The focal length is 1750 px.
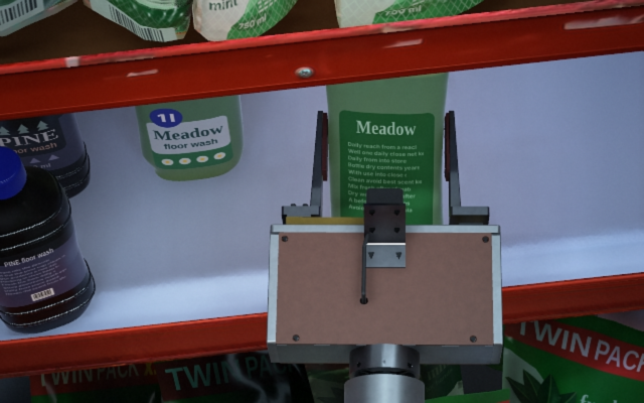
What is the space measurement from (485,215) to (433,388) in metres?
0.388

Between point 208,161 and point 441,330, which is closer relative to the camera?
point 441,330

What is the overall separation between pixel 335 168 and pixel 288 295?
111 millimetres

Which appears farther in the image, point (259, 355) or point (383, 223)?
point (259, 355)

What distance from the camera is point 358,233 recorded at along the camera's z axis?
1.151 meters

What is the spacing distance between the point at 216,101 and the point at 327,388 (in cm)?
30.3

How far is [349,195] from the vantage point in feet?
3.959

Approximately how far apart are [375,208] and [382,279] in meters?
0.049

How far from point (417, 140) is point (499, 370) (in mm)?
504

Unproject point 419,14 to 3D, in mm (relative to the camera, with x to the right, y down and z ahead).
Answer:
(56, -107, 1000)

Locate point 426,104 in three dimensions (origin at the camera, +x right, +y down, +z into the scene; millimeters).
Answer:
(69, -65, 1165)

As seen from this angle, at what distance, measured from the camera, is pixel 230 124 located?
130.5 cm

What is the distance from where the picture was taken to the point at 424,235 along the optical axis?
1.149 meters

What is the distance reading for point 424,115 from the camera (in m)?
1.169

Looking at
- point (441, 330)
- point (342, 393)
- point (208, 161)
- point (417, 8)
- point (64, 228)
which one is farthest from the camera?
point (342, 393)

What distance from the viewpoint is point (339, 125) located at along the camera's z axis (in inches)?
46.55

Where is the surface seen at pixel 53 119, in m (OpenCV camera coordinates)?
(-0.193, -0.059, 1.260)

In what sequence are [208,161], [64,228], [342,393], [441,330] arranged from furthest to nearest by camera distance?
[342,393] → [208,161] → [64,228] → [441,330]

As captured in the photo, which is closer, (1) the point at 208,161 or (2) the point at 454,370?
(1) the point at 208,161

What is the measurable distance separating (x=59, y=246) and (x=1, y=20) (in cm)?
24.7

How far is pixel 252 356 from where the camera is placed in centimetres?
150.5

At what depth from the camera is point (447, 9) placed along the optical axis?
39.64 inches

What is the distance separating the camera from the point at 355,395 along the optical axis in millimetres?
1113
